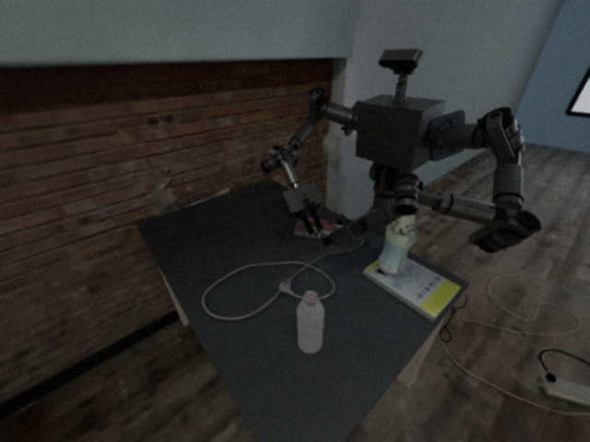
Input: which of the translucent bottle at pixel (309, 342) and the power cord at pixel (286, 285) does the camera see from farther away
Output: the power cord
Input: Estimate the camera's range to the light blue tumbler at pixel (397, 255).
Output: 84.2 centimetres
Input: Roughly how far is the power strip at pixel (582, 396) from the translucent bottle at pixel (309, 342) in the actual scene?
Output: 154.7 centimetres
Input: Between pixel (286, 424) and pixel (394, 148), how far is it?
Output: 100.3 centimetres
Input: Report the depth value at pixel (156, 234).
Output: 116.1 centimetres
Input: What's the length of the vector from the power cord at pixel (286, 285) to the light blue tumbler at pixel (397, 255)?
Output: 38.9 centimetres
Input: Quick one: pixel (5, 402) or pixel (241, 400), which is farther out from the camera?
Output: pixel (5, 402)
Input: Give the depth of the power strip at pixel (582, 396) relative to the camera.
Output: 120.6 centimetres
